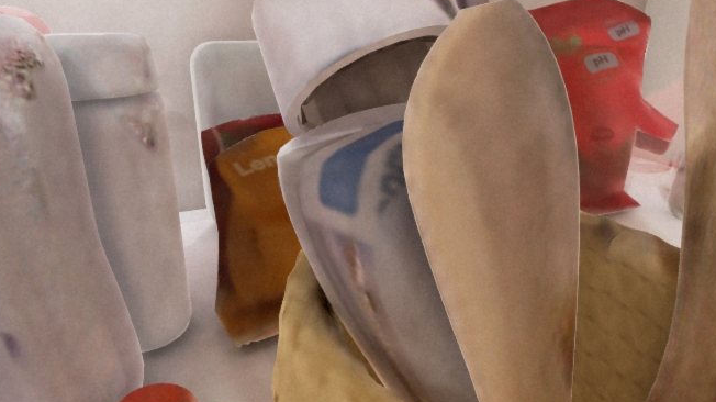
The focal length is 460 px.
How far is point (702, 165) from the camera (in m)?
0.095
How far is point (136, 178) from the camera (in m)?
0.184
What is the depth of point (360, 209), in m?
0.074
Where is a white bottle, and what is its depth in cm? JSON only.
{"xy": [12, 225], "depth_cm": 12.5}
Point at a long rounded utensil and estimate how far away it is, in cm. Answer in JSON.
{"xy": [498, 91], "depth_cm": 5.4}
